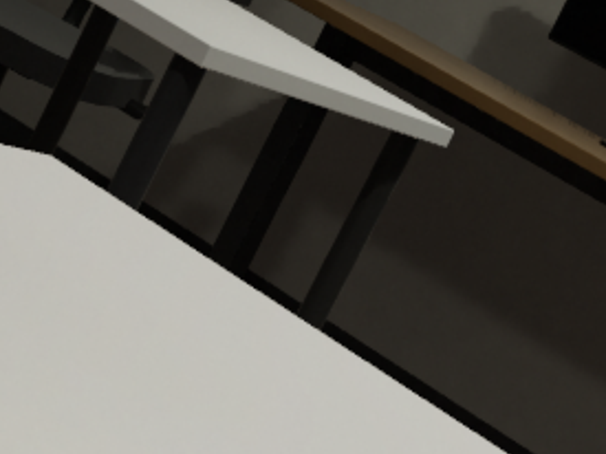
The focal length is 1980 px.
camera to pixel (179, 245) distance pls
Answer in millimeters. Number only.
1005
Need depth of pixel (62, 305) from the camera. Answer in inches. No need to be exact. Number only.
31
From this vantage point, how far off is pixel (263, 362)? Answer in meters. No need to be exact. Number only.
0.86
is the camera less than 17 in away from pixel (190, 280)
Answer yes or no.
no
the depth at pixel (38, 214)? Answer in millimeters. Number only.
918
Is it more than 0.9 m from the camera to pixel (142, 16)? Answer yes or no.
yes
